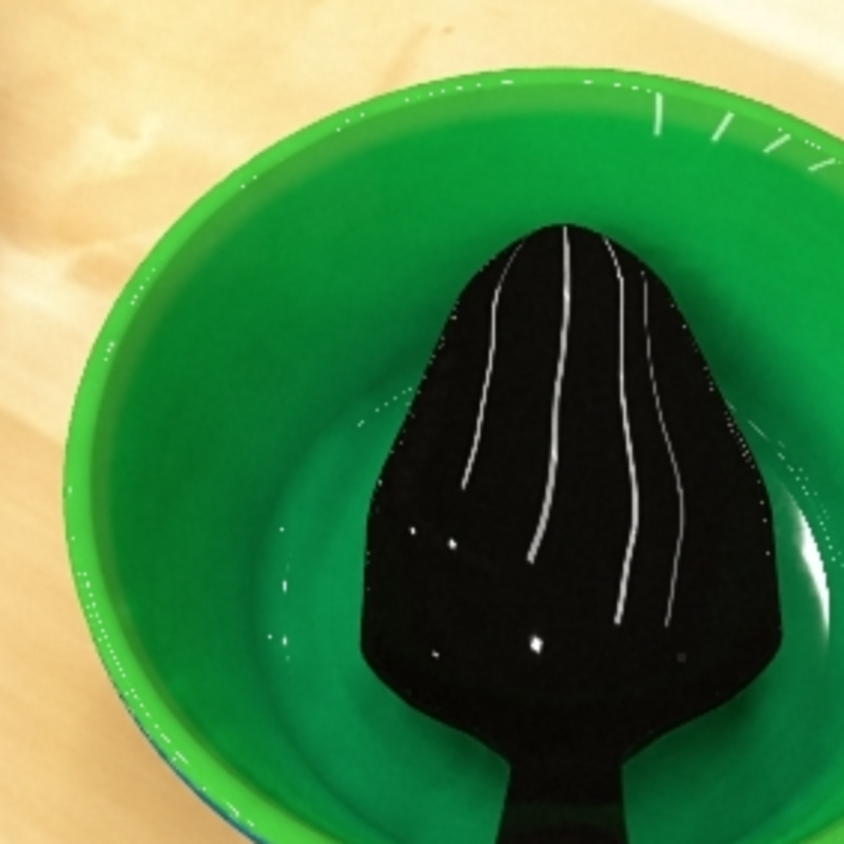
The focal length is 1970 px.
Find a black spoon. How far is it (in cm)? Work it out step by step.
Pixel: (559, 541)
Endpoints: (360, 605), (781, 605)
Apparent span = 781 − 360 = 421 px
Actual span ≈ 5.4 cm
Depth = focal length × actual span / apparent span = 1970 × 5.4 / 421 = 25.3 cm
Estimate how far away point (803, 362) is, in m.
0.275
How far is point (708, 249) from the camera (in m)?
0.277
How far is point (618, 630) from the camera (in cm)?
26.0
